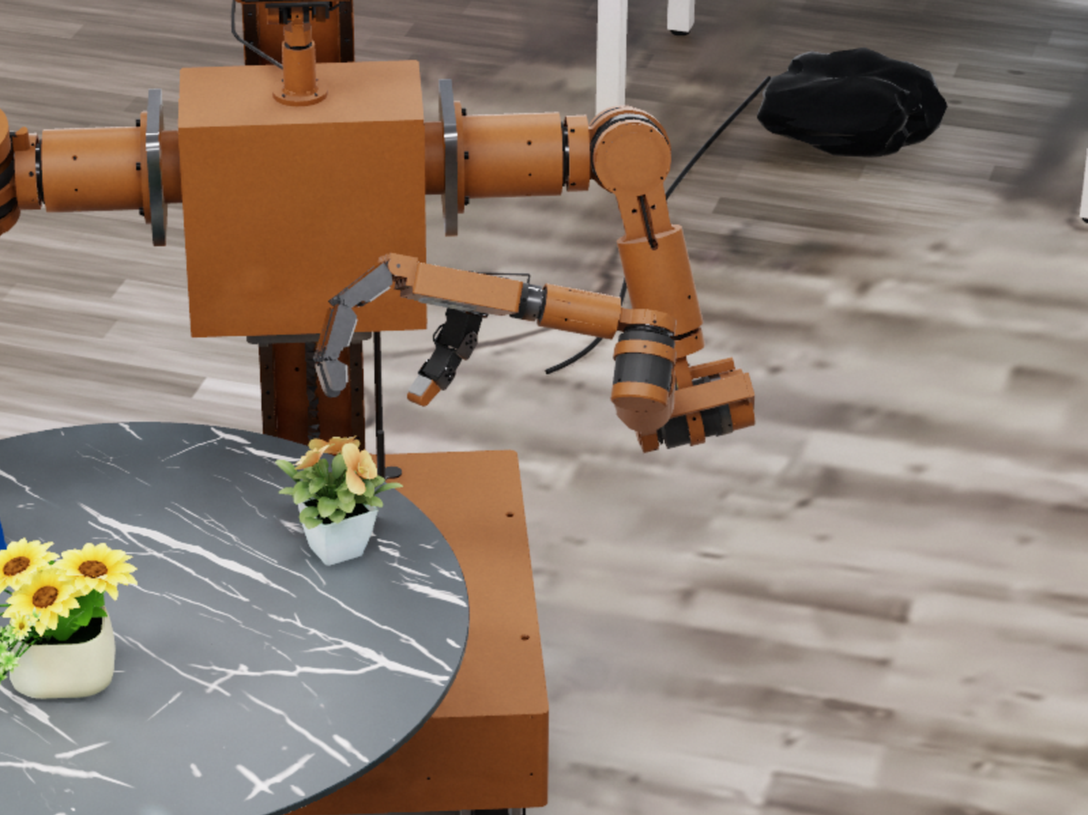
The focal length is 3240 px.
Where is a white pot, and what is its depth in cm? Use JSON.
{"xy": [347, 520], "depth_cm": 370.0}
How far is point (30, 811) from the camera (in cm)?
338.7
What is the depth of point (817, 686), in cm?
470.1
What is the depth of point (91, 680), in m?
3.523
